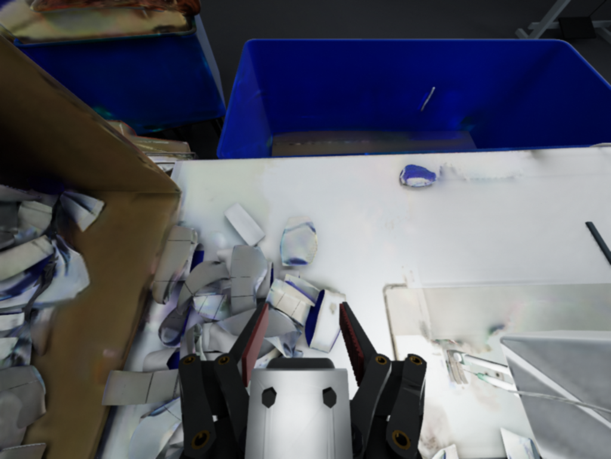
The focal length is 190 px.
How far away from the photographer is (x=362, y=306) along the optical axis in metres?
0.284

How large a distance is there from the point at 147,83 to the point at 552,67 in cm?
138.4

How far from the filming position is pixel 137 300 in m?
0.266

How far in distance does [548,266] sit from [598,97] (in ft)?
1.968

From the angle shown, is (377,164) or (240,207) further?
(377,164)

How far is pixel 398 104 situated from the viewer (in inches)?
29.94

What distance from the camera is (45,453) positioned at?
0.206 m

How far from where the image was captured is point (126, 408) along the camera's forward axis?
0.241 meters

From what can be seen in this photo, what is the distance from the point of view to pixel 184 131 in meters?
1.466

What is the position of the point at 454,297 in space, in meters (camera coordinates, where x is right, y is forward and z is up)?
(0.225, 0.287, -0.102)

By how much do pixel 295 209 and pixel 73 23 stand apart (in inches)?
35.41

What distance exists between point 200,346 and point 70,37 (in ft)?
3.267

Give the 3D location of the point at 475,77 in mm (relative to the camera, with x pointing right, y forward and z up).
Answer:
(600, 670, 535)

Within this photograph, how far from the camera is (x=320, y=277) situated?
30.1cm

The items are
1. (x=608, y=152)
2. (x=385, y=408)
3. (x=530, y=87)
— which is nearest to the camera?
(x=385, y=408)

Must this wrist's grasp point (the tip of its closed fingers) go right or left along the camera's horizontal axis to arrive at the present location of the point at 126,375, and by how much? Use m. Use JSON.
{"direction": "left", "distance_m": 0.206}

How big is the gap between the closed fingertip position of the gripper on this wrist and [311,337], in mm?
100

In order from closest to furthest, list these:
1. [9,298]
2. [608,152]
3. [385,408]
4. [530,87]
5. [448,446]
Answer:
[385,408] → [448,446] → [9,298] → [608,152] → [530,87]

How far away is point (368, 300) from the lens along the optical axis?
11.31 inches

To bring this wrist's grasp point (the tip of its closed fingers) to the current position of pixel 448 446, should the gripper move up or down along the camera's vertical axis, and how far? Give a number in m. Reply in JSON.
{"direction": "down", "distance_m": 0.172}

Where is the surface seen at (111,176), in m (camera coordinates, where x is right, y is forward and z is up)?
(-0.308, 0.302, 0.085)

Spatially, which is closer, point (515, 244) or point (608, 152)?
point (515, 244)

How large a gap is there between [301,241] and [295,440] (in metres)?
0.248

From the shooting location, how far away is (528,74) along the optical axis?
656 mm

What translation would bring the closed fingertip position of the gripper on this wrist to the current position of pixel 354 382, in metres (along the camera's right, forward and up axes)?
(0.066, 0.055, -0.117)

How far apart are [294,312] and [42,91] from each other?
0.350 m

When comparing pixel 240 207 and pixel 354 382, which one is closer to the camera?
pixel 354 382
